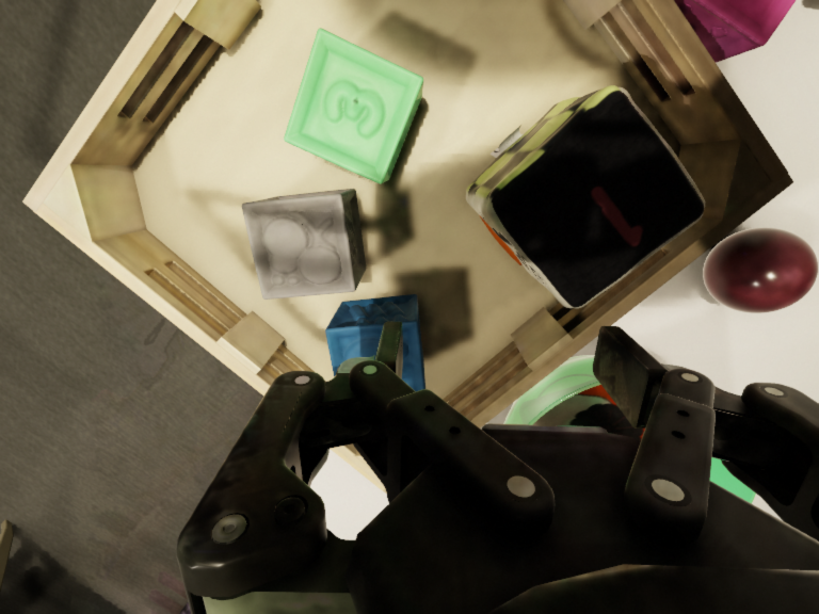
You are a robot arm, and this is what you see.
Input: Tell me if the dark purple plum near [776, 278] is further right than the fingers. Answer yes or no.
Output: Yes
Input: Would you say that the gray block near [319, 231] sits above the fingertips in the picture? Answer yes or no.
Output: Yes
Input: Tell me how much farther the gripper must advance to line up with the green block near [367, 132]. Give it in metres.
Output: Roughly 0.065 metres
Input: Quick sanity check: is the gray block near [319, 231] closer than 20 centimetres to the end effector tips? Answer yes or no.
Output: Yes
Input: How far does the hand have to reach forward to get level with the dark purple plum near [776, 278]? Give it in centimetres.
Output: Roughly 7.2 centimetres
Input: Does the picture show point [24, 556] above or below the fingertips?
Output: Below
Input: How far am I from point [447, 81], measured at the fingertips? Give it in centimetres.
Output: Roughly 16.2 centimetres
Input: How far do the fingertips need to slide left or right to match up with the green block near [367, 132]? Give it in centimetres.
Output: 6.0 centimetres to the left
